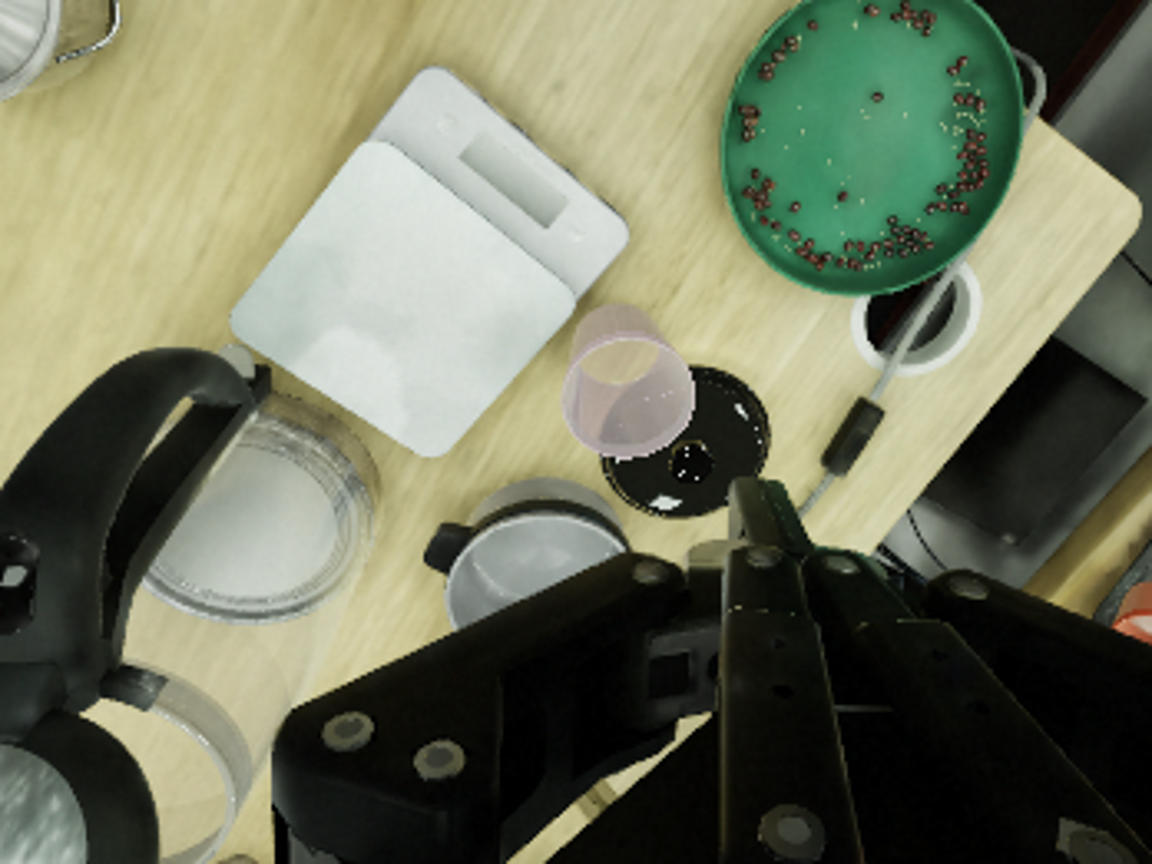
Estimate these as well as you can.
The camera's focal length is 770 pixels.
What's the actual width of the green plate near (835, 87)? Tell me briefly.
Probably around 18.8 cm.
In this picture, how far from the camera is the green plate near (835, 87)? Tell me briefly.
Around 45.6 cm.
